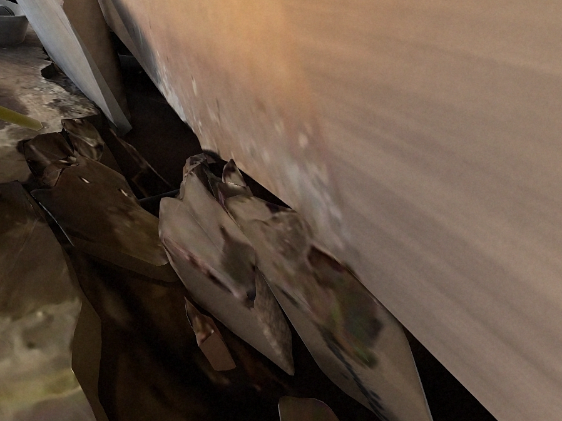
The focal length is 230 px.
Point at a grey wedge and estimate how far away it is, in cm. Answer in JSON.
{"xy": [84, 29], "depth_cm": 30.9}
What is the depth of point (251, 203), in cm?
20.4
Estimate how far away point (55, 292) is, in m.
0.179
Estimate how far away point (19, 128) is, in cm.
30.6
